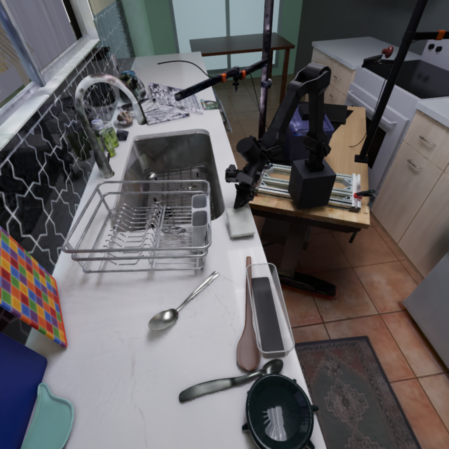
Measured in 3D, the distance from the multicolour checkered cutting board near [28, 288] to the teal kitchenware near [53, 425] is 281 mm.
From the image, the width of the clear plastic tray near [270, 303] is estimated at 82 mm.
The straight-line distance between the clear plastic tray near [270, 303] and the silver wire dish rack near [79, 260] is 509 mm.
